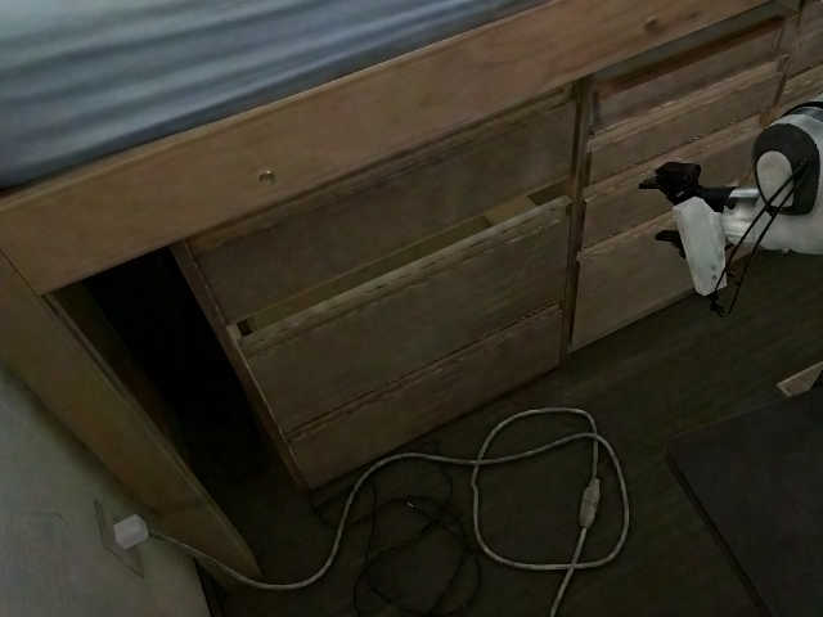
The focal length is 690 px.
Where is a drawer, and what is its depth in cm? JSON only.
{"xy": [327, 453], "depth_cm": 134.8}
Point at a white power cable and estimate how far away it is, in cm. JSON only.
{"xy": [588, 509], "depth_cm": 129.4}
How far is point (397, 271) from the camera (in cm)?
111.5
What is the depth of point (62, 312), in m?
0.764
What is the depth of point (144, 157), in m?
0.652
